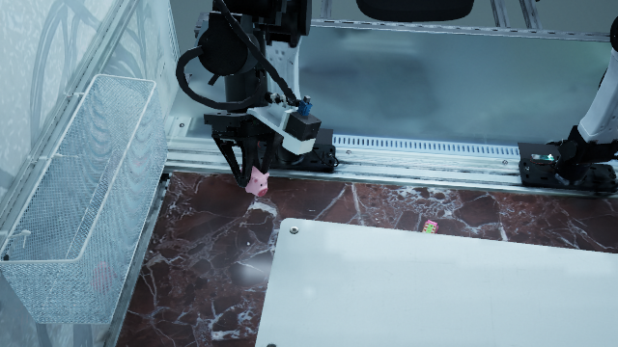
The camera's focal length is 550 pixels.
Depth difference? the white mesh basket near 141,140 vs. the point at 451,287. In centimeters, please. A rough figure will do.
18 centimeters.
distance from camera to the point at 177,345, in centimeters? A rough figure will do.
97 centimeters.
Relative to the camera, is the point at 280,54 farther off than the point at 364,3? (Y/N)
N.
